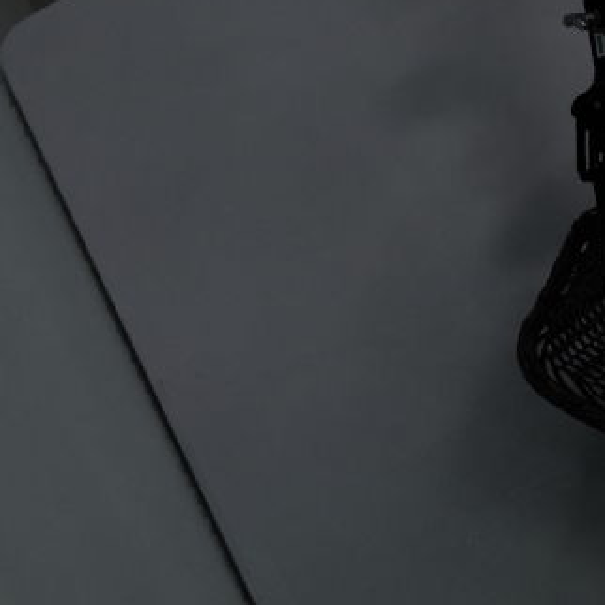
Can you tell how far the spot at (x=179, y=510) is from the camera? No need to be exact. About 1.1 m.
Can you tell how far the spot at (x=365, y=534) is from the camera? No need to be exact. About 1.1 m.
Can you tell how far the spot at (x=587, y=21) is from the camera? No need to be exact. About 1.0 m.
